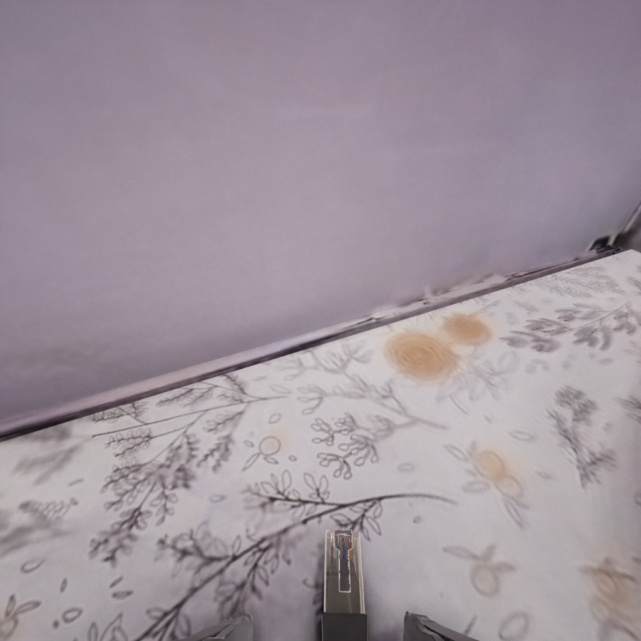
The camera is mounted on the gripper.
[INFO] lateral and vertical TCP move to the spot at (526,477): right 8.3 centimetres; up 0.5 centimetres
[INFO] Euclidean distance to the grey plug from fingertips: 1.0 centimetres
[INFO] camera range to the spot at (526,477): 13.3 centimetres
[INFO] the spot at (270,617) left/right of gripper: left
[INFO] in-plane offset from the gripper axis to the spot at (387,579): right 2.0 centimetres; down 1.3 centimetres
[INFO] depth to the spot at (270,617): 9.9 centimetres
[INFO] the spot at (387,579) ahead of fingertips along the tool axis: 1.7 centimetres
